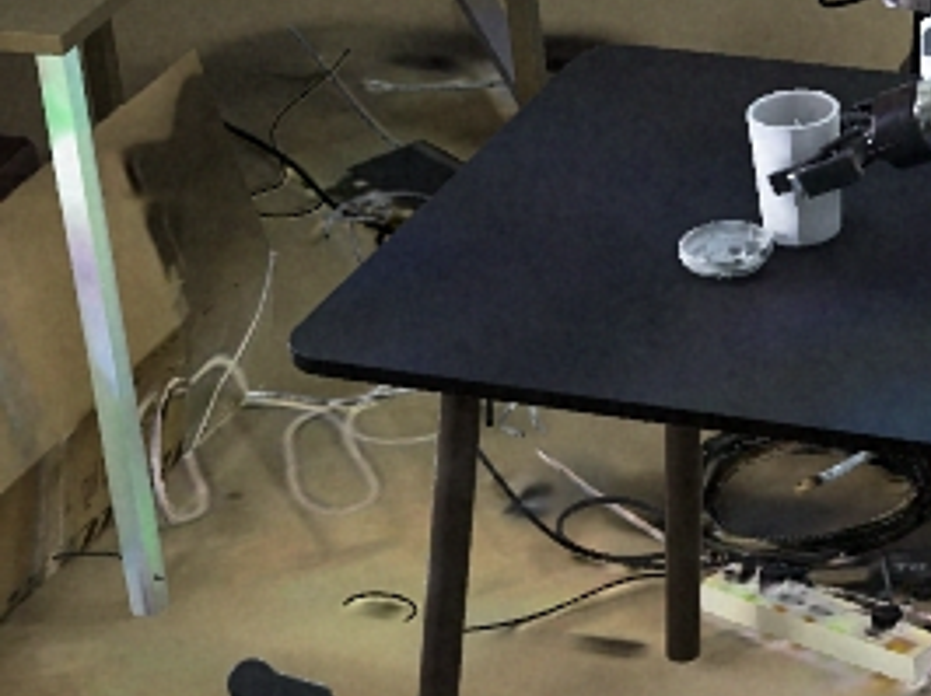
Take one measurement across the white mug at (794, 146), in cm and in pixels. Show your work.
Physical size ≈ 14.4 cm
Edges: (794, 91), (794, 244)
Apparent size = 244 - 91 = 153 px
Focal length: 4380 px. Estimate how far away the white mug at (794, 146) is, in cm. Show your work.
Depth = focal length * physical size / apparent size = 4380 * 14.4 / 153 = 412.2 cm
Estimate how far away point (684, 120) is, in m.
4.34
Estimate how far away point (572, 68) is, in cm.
447.3
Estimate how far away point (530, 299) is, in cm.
402.8
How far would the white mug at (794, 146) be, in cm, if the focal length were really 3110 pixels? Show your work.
Depth = focal length * physical size / apparent size = 3110 * 14.4 / 153 = 292.7 cm
